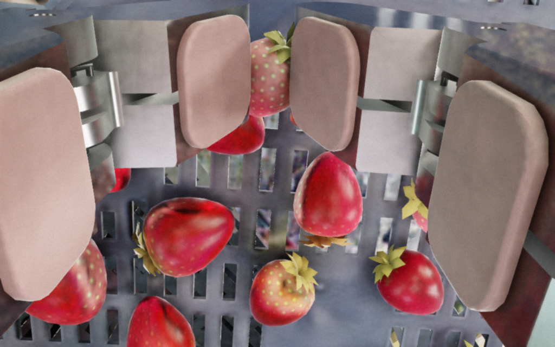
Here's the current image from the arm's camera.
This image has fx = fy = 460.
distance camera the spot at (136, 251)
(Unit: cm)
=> 18.7 centimeters.
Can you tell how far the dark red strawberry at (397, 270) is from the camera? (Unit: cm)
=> 19.8 centimeters.
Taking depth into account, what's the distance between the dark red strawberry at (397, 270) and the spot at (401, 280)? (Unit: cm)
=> 0.5 centimeters.
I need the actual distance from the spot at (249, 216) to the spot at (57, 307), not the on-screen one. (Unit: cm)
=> 8.8 centimeters.
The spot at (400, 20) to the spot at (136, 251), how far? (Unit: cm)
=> 13.6 centimeters.
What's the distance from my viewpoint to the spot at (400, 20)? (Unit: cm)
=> 10.3 centimeters.
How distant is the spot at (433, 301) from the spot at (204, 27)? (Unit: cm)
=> 15.5 centimeters.
